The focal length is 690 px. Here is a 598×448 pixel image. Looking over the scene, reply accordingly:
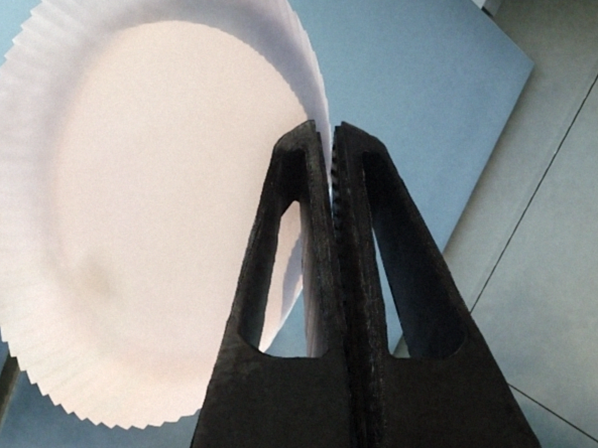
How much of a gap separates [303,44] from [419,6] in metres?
0.62

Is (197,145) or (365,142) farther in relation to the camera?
(197,145)

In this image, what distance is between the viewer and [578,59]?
1055 mm

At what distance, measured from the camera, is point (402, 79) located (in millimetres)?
750

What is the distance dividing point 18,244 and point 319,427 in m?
0.13

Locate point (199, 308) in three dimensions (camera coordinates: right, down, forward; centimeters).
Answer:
(-2.2, 1.9, 15.3)

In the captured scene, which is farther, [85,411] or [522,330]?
[522,330]

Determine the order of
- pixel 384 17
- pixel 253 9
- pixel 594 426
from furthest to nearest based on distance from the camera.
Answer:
1. pixel 594 426
2. pixel 384 17
3. pixel 253 9

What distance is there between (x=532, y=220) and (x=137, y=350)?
100.3 centimetres

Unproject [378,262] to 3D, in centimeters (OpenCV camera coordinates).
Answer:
(10.8, 5.2, 93.4)

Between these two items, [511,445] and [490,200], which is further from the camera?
[490,200]

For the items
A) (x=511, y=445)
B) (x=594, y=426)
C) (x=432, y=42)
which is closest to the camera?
(x=511, y=445)

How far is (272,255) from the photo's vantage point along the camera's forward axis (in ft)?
0.36

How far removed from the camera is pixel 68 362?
162mm

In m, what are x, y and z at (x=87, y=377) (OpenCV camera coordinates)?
(-0.049, 0.035, 0.159)

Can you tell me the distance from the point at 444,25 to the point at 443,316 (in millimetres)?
734

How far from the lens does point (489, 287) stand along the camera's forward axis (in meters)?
1.11

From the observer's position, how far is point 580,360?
103.4cm

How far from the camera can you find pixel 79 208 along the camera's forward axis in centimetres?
17.5

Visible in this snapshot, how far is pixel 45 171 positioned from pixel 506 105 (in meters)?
0.96

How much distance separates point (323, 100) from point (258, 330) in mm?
53

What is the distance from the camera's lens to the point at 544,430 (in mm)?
1057

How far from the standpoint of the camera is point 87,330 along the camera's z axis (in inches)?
6.68
